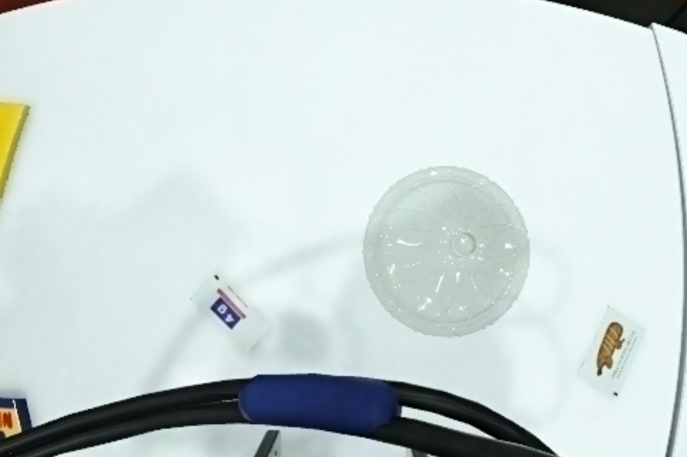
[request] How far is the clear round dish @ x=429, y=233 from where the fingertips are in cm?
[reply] Around 14.5 cm
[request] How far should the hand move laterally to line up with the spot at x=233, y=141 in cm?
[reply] Left 9.0 cm
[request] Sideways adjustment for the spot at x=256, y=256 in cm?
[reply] Left 6.8 cm
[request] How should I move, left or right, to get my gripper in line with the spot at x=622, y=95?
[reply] Right
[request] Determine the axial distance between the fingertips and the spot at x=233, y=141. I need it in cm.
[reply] Around 13.1 cm
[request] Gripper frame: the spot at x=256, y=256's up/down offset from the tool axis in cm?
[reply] Up 8.5 cm
